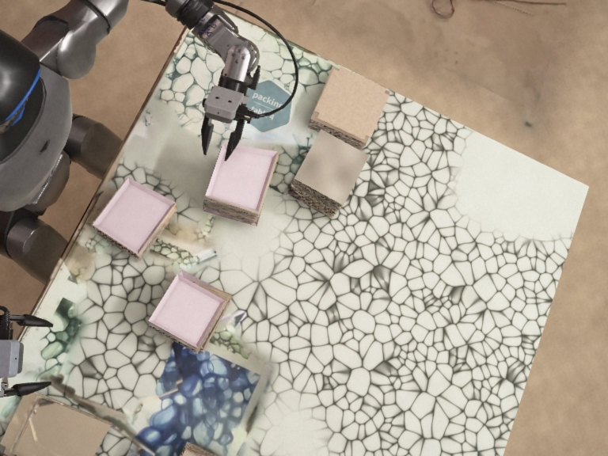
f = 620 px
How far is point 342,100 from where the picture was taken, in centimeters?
122 cm.
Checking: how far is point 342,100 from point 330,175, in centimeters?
19 cm.
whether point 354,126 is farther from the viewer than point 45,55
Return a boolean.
True
